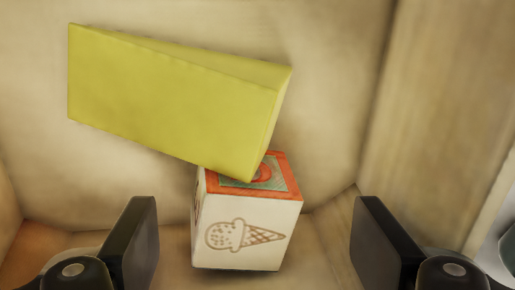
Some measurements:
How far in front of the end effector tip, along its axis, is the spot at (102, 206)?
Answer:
15 millimetres
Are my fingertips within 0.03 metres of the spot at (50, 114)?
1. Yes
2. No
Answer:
2. No
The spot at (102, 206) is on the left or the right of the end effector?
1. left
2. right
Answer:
1. left
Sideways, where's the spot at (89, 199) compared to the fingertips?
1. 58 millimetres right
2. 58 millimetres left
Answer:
2. 58 millimetres left
